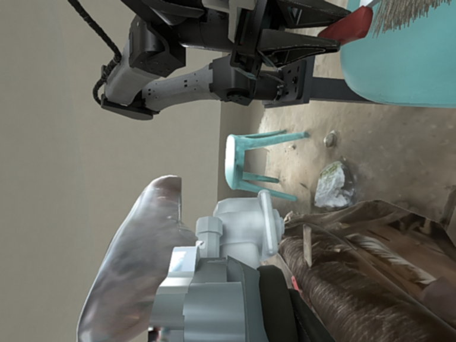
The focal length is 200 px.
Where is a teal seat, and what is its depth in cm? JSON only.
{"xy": [234, 180], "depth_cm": 112.8}
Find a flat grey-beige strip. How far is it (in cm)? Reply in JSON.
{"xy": [307, 247], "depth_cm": 38.3}
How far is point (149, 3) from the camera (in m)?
0.192
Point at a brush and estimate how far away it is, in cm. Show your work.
Location: (352, 27)
Edge pixels: (325, 28), (438, 5)
Apparent size = sqrt((438 - 325)**2 + (28 - 5)**2) = 115 px
Real size ~ 9.5 cm
Distance from the camera = focal length * real size / apparent size = 200 * 9.5 / 115 = 16.5 cm
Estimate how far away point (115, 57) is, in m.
0.331
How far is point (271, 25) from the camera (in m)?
0.227
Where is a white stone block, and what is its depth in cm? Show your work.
Location: (329, 190)
Edge pixels: (333, 165), (333, 207)
Apparent size = 207 - 165 = 42 px
Real size ~ 17.6 cm
Distance from the camera = focal length * real size / apparent size = 200 * 17.6 / 42 = 83.8 cm
